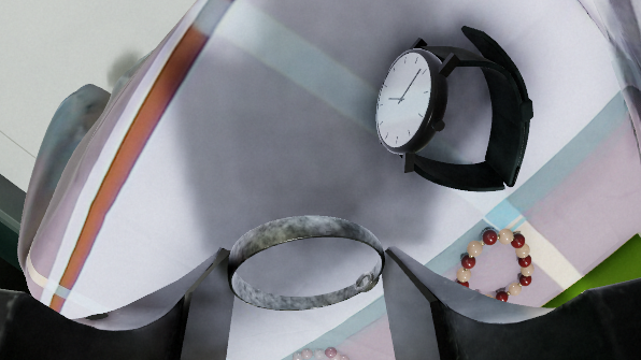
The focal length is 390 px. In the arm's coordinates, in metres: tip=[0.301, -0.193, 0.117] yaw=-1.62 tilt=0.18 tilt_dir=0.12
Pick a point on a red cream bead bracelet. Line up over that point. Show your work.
Red cream bead bracelet: at (523, 254)
Where the gripper would land: (307, 197)
Offset right in the image ≈ 0.115 m
Offset up in the image ≈ -0.034 m
Image right, in the arm's axes = (cos(yaw), sin(yaw)) = (cos(-1.62), sin(-1.62)) = (-0.049, -0.999)
Image up, in the arm's axes = (-sin(yaw), cos(yaw)) = (0.999, -0.049)
Move = offset right × image right + offset up × image up = 0.115 × (-0.049, -0.999) + (-0.034) × (0.999, -0.049) = (-0.040, -0.113) m
Target = tip + move = (0.301, -0.193) + (-0.040, -0.113) = (0.261, -0.306) m
Length of the move = √((-0.040)² + (-0.113)²) = 0.120 m
Lined up already (within 0.02 m)? 0.120 ≥ 0.02, so no
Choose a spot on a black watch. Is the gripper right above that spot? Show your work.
Black watch: at (417, 89)
Where the gripper would land: (307, 197)
Offset right in the image ≈ 0.035 m
Offset up in the image ≈ 0.060 m
Image right, in the arm's axes = (cos(yaw), sin(yaw)) = (cos(-1.62), sin(-1.62)) = (-0.049, -0.999)
Image up, in the arm's axes = (-sin(yaw), cos(yaw)) = (0.999, -0.049)
Move = offset right × image right + offset up × image up = 0.035 × (-0.049, -0.999) + 0.060 × (0.999, -0.049) = (0.058, -0.038) m
Target = tip + move = (0.301, -0.193) + (0.058, -0.038) = (0.359, -0.231) m
Length of the move = √(0.058² + (-0.038)²) = 0.069 m
Lined up (within 0.02 m)? 0.069 ≥ 0.02, so no
